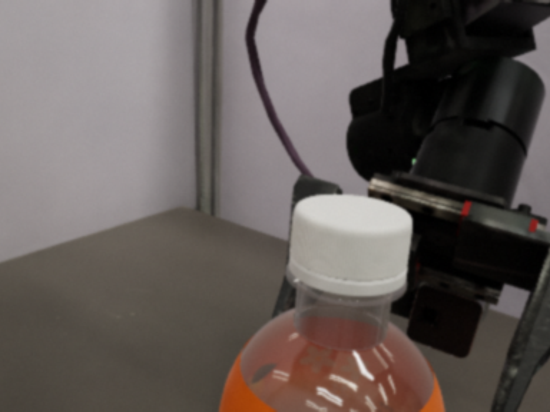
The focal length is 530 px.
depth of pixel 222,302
About 52.7 centimetres

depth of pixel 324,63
About 65.0 centimetres

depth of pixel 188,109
About 75.7 centimetres

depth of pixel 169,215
About 75.0 centimetres

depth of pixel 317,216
About 12.8 centimetres

